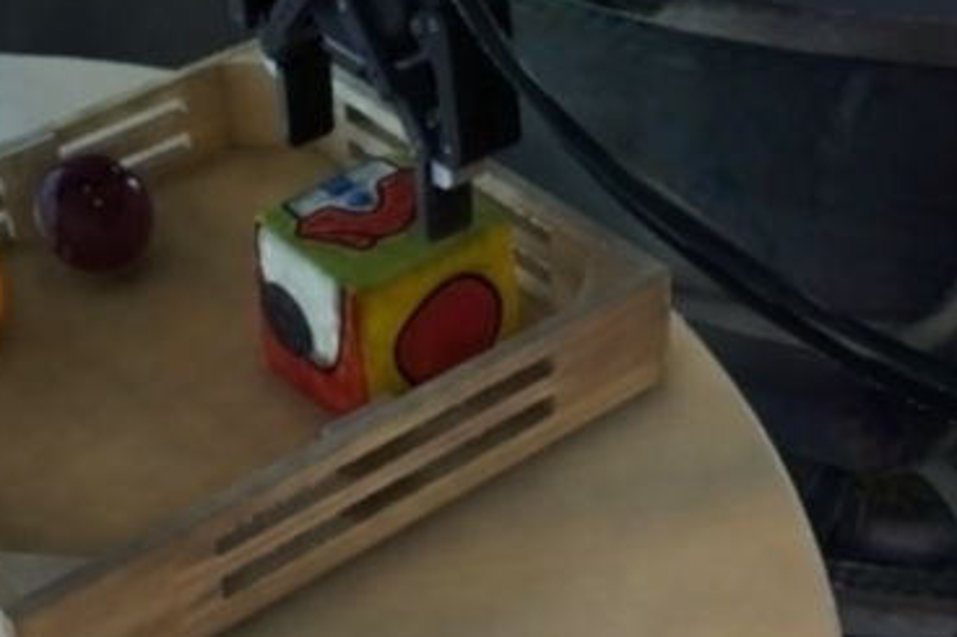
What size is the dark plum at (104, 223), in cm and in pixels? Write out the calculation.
True size ≈ 5.5 cm
Edge pixels: (52, 171), (140, 259)
Apparent size = sqrt((140 - 52)^2 + (259 - 171)^2) = 124 px
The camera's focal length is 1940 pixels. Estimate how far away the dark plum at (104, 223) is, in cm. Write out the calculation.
Distance from the camera = focal length * true size / apparent size = 1940 * 5.5 / 124 = 86.0 cm
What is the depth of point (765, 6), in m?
1.06
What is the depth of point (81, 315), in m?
0.86
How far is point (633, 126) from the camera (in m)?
1.18
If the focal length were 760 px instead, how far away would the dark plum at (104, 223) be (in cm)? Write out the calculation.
Distance from the camera = focal length * true size / apparent size = 760 * 5.5 / 124 = 33.7 cm
